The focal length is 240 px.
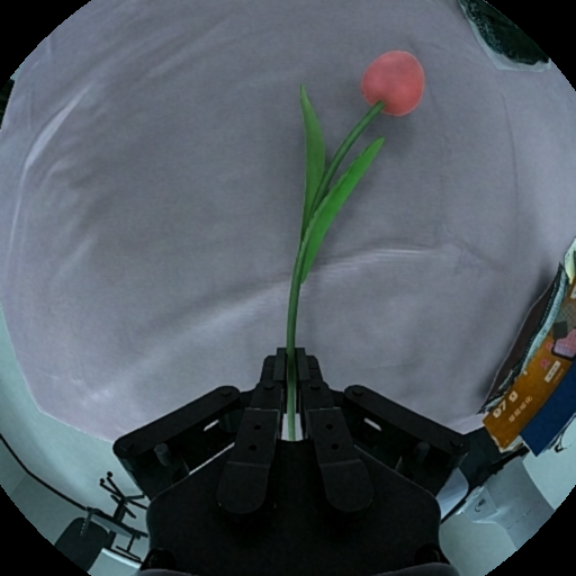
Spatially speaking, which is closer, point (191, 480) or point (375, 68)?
point (191, 480)

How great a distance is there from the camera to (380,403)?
0.09m

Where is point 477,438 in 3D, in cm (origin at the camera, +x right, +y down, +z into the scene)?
(44.7, 35.4, 36.1)

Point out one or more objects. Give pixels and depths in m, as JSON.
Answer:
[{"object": "brown snack bag", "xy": [529, 334], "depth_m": 0.163}, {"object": "red tulip", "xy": [395, 88], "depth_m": 0.084}]

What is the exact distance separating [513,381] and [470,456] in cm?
39.4

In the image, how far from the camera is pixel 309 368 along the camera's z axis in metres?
0.12

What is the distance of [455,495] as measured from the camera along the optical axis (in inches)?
10.16

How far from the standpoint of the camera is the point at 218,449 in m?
0.08

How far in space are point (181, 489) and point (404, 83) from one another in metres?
0.19

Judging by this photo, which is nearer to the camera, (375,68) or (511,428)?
(375,68)

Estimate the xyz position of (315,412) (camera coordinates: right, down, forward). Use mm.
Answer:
(10, 44, 77)

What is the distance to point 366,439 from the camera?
8.7cm

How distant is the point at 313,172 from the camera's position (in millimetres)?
119

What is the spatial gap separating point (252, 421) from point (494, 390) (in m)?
0.27

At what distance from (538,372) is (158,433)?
31.5 cm

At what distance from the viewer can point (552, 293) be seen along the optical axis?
14.4cm

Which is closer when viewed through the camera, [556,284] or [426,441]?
[426,441]

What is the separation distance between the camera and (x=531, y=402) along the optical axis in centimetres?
13.2
